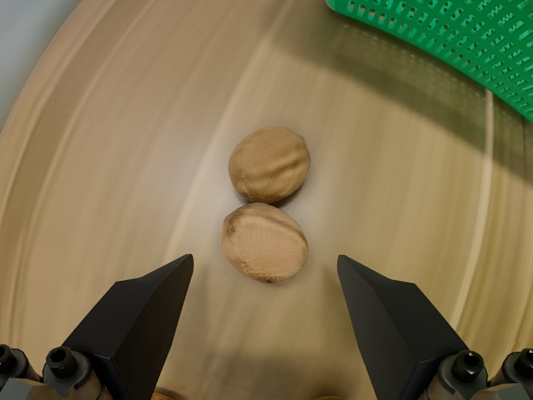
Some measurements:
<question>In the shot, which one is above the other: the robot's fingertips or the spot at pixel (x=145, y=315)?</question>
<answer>In the shot, the robot's fingertips are above the spot at pixel (x=145, y=315).</answer>
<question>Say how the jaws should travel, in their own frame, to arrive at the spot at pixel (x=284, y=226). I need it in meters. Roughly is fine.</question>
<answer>0.01 m to the right, 0.01 m up and 0.01 m forward, gripper frame.</answer>
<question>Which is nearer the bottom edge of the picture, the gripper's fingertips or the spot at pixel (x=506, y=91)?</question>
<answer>The gripper's fingertips are nearer the bottom of the picture than the spot at pixel (x=506, y=91).</answer>
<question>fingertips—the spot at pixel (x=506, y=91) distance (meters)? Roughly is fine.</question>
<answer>I estimate 0.19 m.</answer>
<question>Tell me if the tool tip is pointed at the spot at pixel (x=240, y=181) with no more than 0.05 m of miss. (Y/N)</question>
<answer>Y</answer>
